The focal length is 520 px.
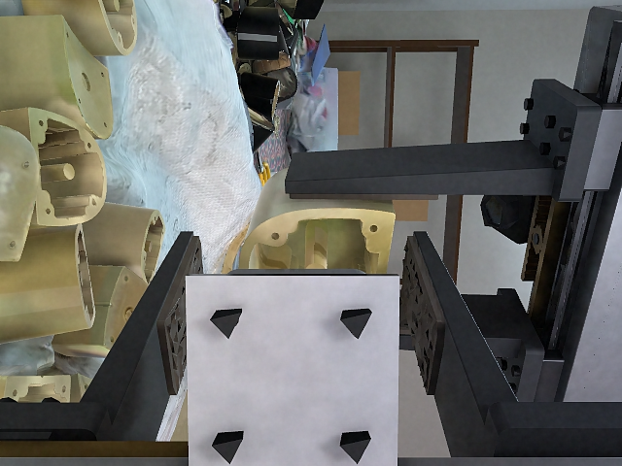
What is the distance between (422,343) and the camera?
142 mm

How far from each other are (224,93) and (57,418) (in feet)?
1.14

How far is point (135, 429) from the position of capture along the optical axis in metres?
0.11

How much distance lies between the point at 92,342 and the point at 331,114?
116.0 cm

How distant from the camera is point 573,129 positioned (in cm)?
13.6

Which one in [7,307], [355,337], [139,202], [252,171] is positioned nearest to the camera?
[355,337]

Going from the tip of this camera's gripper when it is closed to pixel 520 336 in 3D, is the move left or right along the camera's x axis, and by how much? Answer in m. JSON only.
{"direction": "right", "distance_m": 0.073}

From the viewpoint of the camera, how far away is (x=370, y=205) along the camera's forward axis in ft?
0.51

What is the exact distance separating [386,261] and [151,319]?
0.235 feet

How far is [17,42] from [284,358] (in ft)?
0.73

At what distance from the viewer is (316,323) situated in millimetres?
66

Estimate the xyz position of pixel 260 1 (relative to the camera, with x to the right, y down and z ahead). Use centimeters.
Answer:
(-6.1, -28.3, 63.7)

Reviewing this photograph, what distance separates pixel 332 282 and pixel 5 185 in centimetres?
16.4

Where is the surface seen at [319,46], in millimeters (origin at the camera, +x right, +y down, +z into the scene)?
(22, -498, 1387)

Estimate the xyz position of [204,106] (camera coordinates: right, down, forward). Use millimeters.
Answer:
(-82, -98, 401)

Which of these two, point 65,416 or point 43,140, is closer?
point 65,416

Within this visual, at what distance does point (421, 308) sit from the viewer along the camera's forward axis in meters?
0.14

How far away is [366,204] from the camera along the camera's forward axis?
0.16 meters

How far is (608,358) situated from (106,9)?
0.866 ft

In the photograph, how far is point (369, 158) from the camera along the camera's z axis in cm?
16.6

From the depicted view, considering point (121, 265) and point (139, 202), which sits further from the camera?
point (139, 202)

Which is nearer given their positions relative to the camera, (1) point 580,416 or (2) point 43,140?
(1) point 580,416

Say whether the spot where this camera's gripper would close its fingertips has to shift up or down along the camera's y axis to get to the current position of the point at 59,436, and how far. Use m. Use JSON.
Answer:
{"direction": "down", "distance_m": 0.024}

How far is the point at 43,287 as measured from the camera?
21.0 cm

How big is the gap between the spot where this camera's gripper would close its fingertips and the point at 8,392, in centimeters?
11.4

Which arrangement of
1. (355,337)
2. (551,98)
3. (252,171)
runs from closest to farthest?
(355,337), (551,98), (252,171)

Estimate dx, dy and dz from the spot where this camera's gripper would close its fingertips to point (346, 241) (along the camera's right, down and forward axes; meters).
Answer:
(0.015, -0.008, 0.018)
